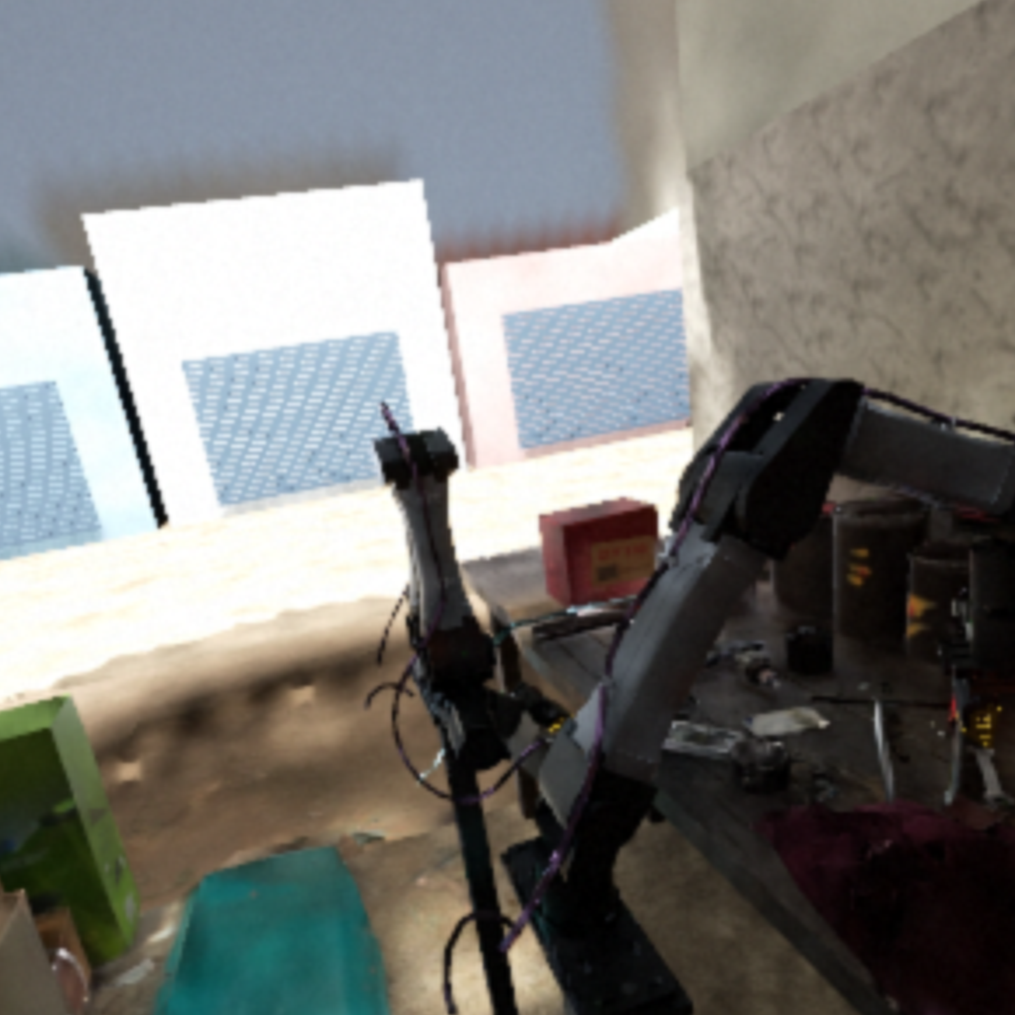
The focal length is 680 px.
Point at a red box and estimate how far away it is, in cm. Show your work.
Position in the image: (610, 554)
Endpoints: (543, 559), (661, 544)
Apparent size = √((661 − 543)² + (559 − 544)²) = 119 px
Physical size ≈ 22.5 cm
Distance from the camera = focal length × physical size ÷ apparent size = 680 × 22.5 ÷ 119 = 128.6 cm
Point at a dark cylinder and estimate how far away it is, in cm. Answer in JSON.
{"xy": [883, 565], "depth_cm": 92.4}
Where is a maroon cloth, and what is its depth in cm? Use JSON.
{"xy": [967, 971], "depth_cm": 44.2}
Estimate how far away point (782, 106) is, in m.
1.054
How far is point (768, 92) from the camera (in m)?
1.075
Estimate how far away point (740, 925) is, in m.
1.444
